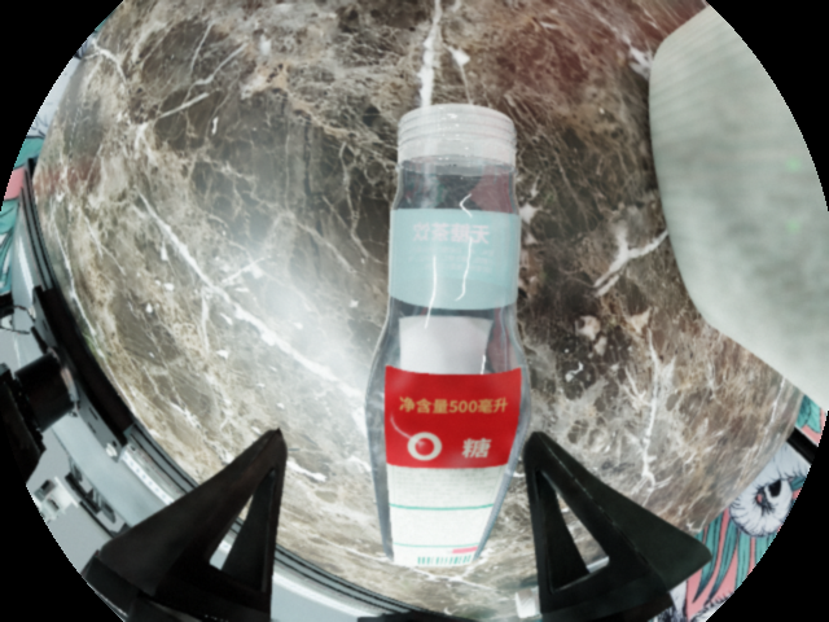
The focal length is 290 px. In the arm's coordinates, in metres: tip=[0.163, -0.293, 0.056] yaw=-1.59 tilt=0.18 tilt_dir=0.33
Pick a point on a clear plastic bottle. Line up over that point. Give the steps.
Clear plastic bottle: at (448, 213)
Going straight down, the gripper lands at: (411, 387)
Error right in the picture ≈ 0.009 m
Error up in the picture ≈ 0.081 m
Picture right, in the arm's axes = (cos(yaw), sin(yaw)) = (cos(-1.59), sin(-1.59)) = (-0.019, -1.000)
Picture up, in the arm's axes = (-sin(yaw), cos(yaw)) = (1.000, -0.019)
Move = error right × picture right + error up × picture up = 0.009 × (-0.019, -1.000) + 0.081 × (1.000, -0.019) = (0.081, -0.011) m
Goal = tip + move = (0.163, -0.293) + (0.081, -0.011) = (0.244, -0.304) m
Distance to move = √(0.081² + (-0.011)²) = 0.082 m
Lined up to begin with (within 0.02 m)? 0.082 ≥ 0.02, so no
